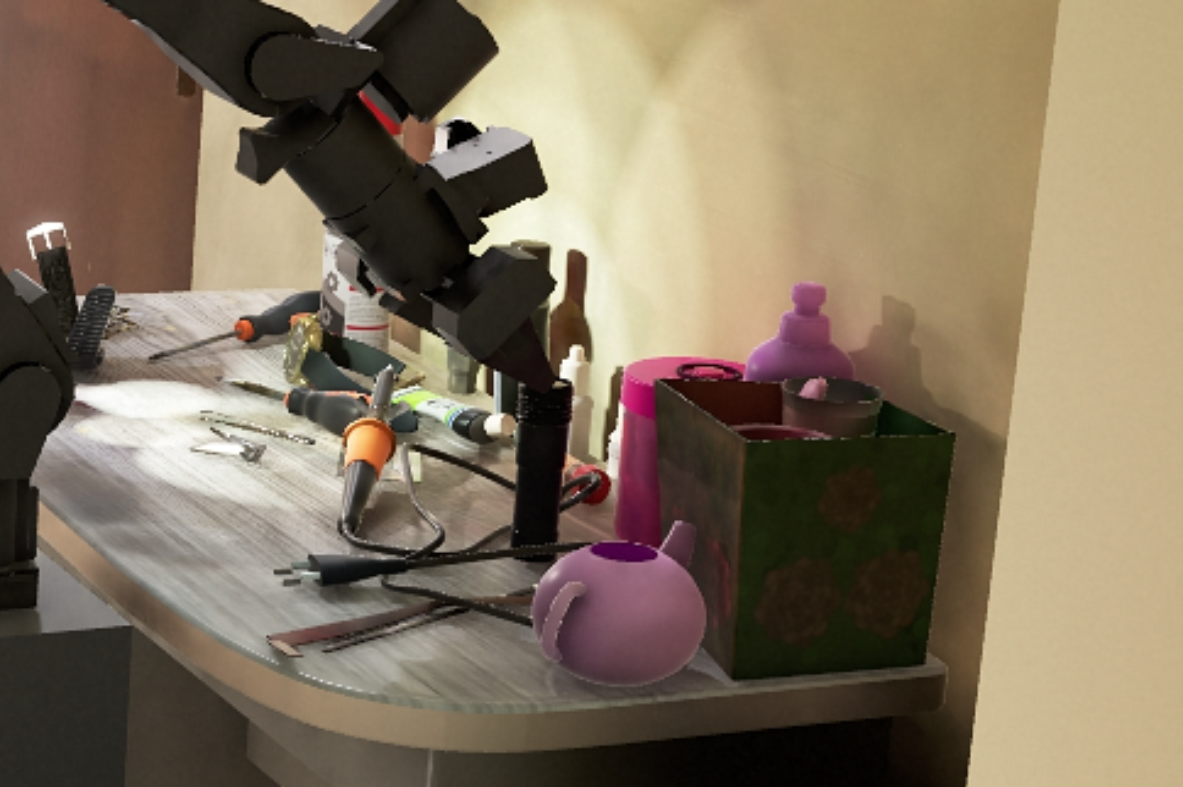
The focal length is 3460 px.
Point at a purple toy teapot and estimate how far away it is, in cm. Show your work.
Pixel: (580, 624)
Edge pixels: (535, 637), (701, 591)
Size in the image = sqrt((701 - 535)**2 + (637 - 591)**2) = 172 px
Actual size ~ 8.8 cm
Depth = focal length * actual size / size in the image = 3460 * 8.8 / 172 = 177.0 cm
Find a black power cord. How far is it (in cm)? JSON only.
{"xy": [328, 565], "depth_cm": 189.6}
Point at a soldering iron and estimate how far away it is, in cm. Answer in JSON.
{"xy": [360, 475], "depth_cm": 204.3}
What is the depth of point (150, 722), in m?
2.606
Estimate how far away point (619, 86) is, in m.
2.180
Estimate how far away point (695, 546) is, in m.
1.851
